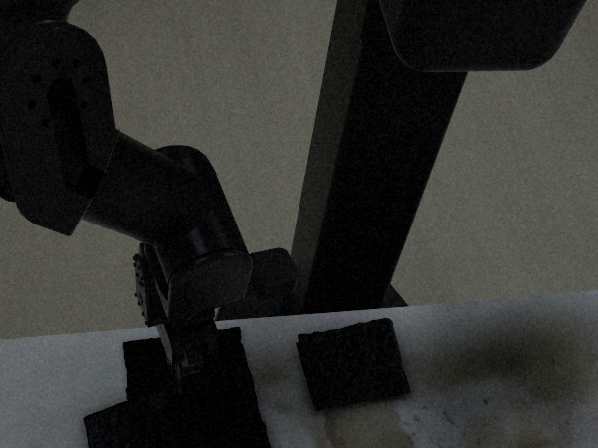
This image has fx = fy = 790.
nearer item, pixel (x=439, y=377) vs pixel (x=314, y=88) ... Pixel (x=439, y=377).
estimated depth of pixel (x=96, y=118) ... 0.5 meters.
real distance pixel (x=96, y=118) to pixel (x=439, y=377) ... 0.7 meters.
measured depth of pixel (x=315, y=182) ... 1.3 meters.
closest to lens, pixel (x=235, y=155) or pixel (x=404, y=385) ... Pixel (x=404, y=385).
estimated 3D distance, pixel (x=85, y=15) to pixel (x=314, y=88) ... 0.8 meters.
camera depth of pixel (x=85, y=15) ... 2.7 meters.
